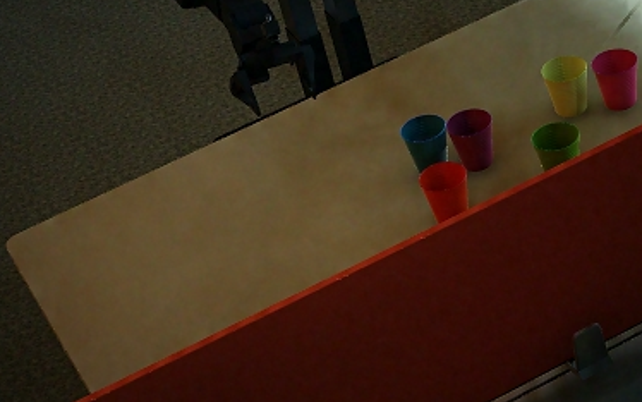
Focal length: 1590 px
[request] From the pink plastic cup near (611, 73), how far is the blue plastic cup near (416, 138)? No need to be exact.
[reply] 0.4m.
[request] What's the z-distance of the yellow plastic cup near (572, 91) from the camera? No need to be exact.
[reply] 2.6m.
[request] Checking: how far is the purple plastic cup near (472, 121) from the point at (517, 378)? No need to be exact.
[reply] 0.7m.
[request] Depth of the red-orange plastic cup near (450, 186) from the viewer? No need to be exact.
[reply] 2.5m.
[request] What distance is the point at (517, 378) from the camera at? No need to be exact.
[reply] 2.1m.
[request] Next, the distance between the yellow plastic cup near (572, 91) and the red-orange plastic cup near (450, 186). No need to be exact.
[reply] 0.3m.
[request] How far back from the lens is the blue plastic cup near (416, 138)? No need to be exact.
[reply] 2.7m.
